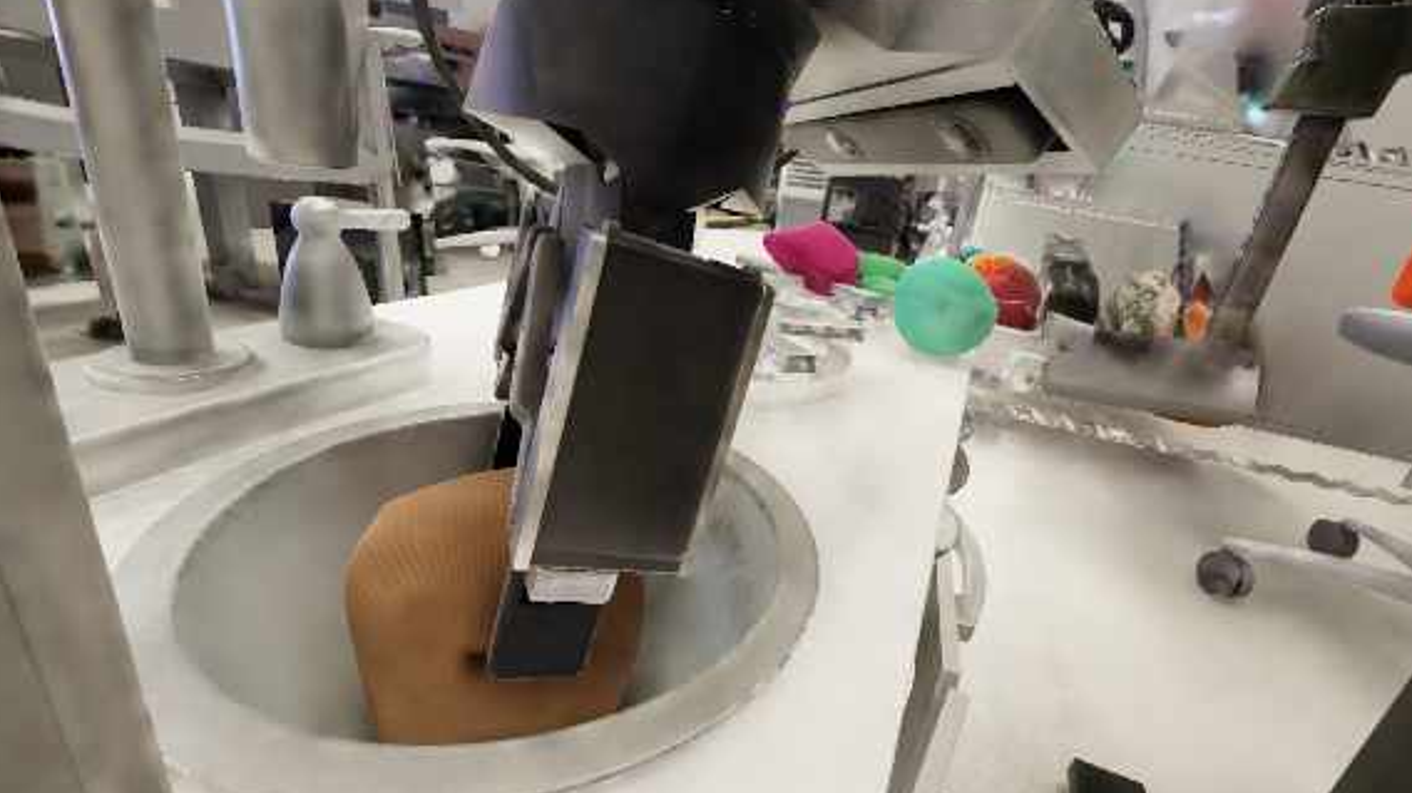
So how far away from us is the green ball at (x=930, y=294) in this picture, in centimeters? No need to be exact.
37
Width of the green ball at (x=930, y=294) please. Answer in centimeters. No need to be exact.
6
If you stretched a string from the tap knob at (x=309, y=274) straight to the green ball at (x=930, y=294), how long would it be, in centimeters? No need to be exact.
30
